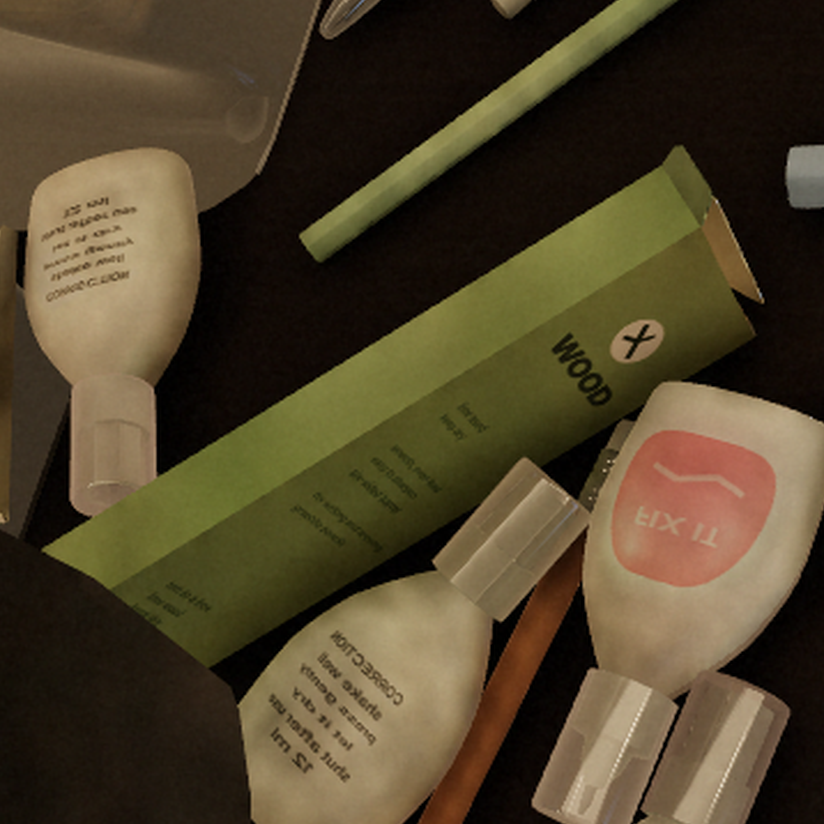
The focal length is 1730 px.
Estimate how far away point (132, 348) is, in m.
0.345
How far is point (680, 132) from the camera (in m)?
0.343
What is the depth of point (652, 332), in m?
0.304
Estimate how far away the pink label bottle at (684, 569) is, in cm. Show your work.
Physical span ≈ 5.2 cm
Edges: (637, 683), (757, 398)
Span in pixels = √((757 - 637)² + (683 - 398)²) = 309 px
Depth = focal length · physical span / span in pixels = 1730 · 5.2 / 309 = 29.1 cm
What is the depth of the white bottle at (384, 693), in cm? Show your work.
Physical span ≈ 5.2 cm
Edges: (255, 822), (475, 603)
Span in pixels = √((475 - 255)² + (822 - 603)²) = 310 px
Depth = focal length · physical span / span in pixels = 1730 · 5.2 / 310 = 29.0 cm
